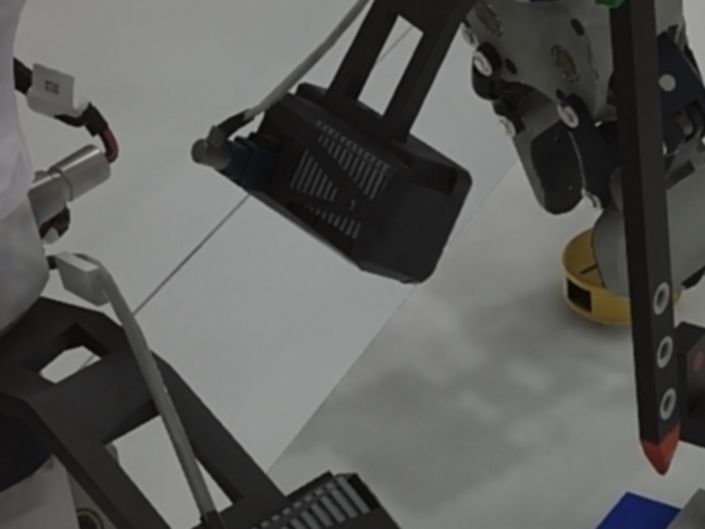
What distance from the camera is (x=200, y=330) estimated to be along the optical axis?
230.2cm

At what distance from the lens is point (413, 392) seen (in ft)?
3.296

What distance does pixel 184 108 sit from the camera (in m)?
2.578

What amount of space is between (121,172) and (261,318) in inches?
9.94

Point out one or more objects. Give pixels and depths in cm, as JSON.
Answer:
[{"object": "rod", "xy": [656, 364], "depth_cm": 80.3}]

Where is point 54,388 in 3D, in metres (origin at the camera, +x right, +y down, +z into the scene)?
(-0.065, 0.027, 0.667)

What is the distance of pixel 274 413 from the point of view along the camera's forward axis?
86.89 inches

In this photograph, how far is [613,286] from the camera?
0.979 meters

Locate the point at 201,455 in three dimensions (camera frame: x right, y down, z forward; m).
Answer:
(-0.033, 0.041, 0.668)

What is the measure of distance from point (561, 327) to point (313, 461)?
0.344 feet

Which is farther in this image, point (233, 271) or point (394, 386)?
point (233, 271)

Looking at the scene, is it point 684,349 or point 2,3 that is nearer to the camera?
point 2,3

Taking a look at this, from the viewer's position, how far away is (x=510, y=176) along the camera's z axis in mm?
1108

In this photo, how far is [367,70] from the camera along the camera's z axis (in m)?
0.917

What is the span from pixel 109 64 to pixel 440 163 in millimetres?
1773

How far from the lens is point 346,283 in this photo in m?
2.339

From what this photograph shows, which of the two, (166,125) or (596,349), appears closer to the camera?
(596,349)

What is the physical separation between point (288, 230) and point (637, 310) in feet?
5.309
